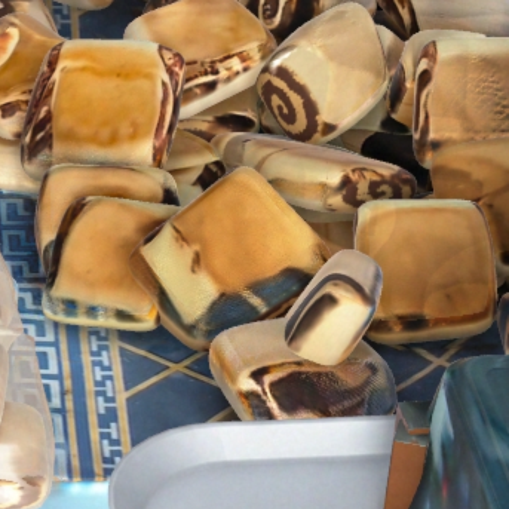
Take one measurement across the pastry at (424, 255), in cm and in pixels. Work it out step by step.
True size ≈ 10.9 cm
Edge pixels: (419, 200), (432, 341)
Size in pixels = √((432 − 419)² + (341 − 200)²) = 142 px
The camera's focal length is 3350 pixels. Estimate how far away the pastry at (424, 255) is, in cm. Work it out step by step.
Distance from the camera = focal length × true size ÷ size in pixels = 3350 × 10.9 ÷ 142 = 257.1 cm
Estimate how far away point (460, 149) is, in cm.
254.4
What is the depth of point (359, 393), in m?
2.360
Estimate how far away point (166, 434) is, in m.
2.214
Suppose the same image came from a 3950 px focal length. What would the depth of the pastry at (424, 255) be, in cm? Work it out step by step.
Distance from the camera = focal length × true size ÷ size in pixels = 3950 × 10.9 ÷ 142 = 303.2 cm
